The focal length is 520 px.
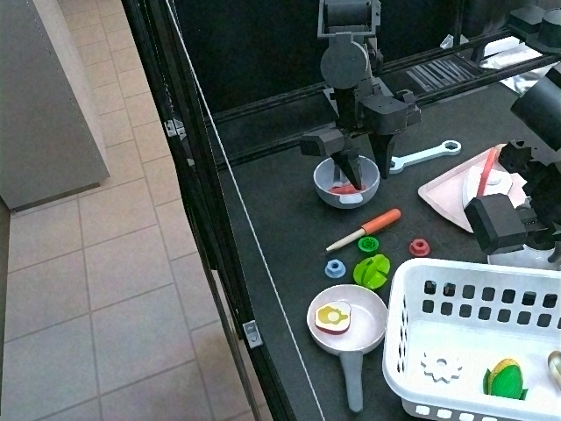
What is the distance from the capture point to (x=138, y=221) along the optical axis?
7.111 feet

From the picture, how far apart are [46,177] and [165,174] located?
0.504 meters

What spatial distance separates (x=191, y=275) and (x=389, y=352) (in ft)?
4.534

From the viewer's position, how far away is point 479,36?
135.0 cm

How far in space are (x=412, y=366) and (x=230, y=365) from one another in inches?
39.55

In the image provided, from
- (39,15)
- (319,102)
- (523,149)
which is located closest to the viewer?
(523,149)

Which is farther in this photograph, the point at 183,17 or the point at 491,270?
the point at 183,17

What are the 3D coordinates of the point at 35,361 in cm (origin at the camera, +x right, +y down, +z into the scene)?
(-81.0, 50.0, 171.2)

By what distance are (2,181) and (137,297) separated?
84.7cm

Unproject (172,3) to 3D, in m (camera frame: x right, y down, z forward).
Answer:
(-0.091, -0.174, 0.437)

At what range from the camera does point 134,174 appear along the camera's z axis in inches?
94.98

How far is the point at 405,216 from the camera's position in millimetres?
927

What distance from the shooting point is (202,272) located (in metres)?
1.913

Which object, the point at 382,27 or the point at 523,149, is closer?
the point at 523,149

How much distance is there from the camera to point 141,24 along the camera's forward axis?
1027 millimetres

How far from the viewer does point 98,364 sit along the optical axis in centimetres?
167.5

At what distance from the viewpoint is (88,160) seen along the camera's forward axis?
225.8 cm

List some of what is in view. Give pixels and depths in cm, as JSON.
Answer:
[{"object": "blue nut", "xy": [331, 272], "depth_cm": 84.0}, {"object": "white gear", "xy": [440, 374], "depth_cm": 68.4}]
